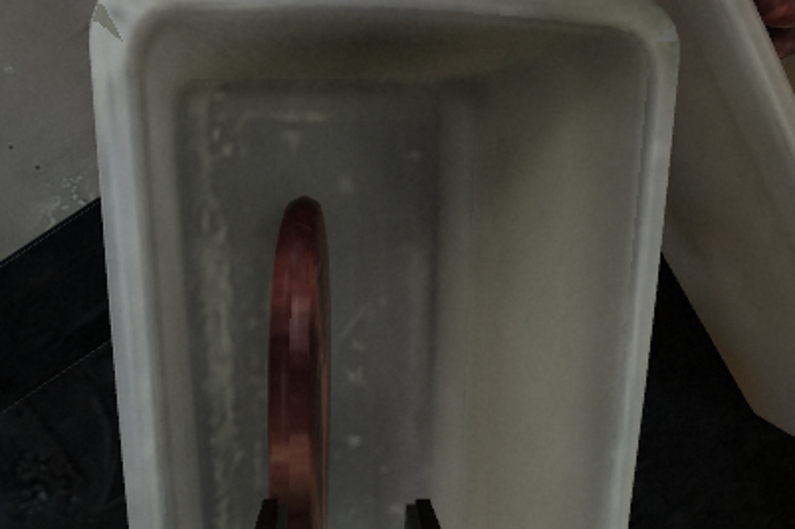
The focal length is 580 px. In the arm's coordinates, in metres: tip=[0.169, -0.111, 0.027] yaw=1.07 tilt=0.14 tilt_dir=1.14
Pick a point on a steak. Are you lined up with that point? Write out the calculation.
Steak: at (300, 302)
Going straight down, the gripper lands at: (322, 437)
Offset right in the picture ≈ -0.010 m
Offset up in the picture ≈ 0.057 m
Picture right, in the arm's axes = (cos(yaw), sin(yaw)) = (cos(1.07), sin(1.07)) = (0.480, 0.877)
Picture up, in the arm's axes = (-sin(yaw), cos(yaw)) = (-0.877, 0.480)
Move = offset right × picture right + offset up × picture up = -0.010 × (0.480, 0.877) + 0.057 × (-0.877, 0.480) = (-0.055, 0.019) m
Goal = tip + move = (0.169, -0.111) + (-0.055, 0.019) = (0.114, -0.092) m
Distance to move = √((-0.055)² + 0.019²) = 0.058 m
Lined up (within 0.02 m)? 0.058 ≥ 0.02, so no
